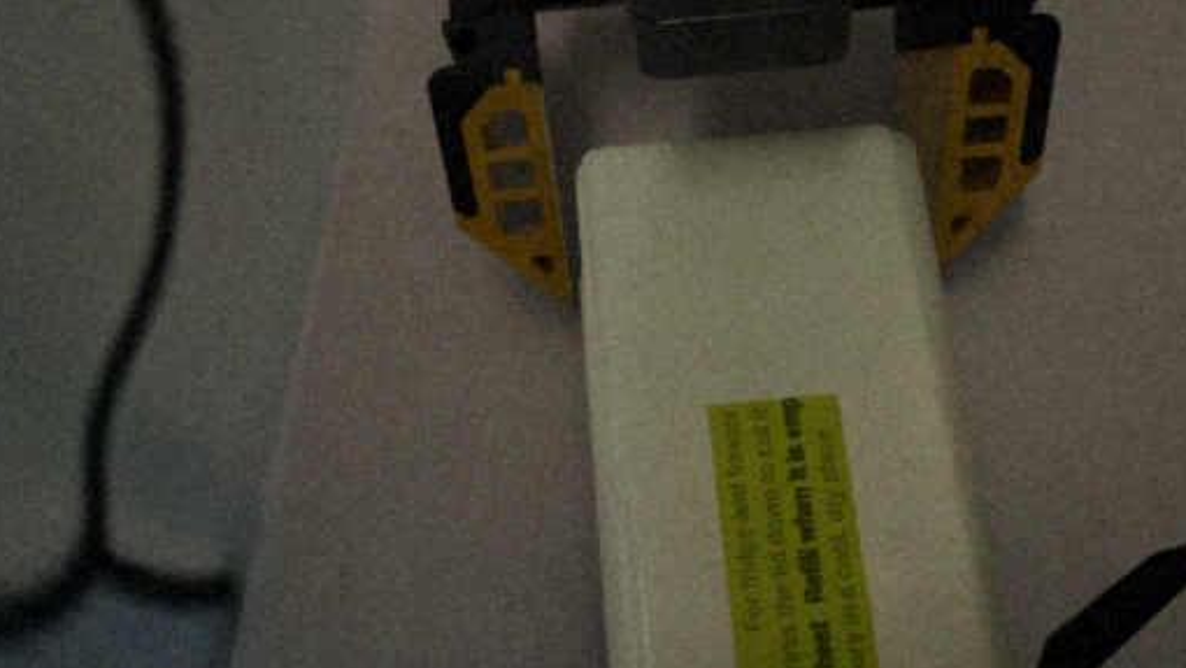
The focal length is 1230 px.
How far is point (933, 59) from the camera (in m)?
0.32
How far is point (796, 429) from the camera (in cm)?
25.9
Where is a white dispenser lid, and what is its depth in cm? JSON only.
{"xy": [833, 401], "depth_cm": 26.1}
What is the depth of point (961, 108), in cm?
30.3
